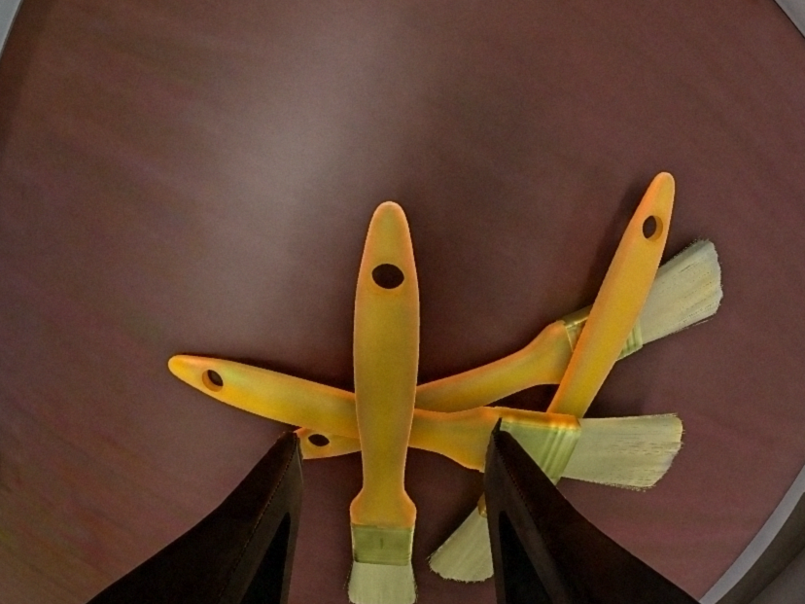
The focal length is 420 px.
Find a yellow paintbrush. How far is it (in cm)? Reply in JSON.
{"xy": [397, 378], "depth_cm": 10.0}
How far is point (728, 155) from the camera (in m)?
0.13
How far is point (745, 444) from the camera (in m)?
0.15
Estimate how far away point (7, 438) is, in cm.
12.0
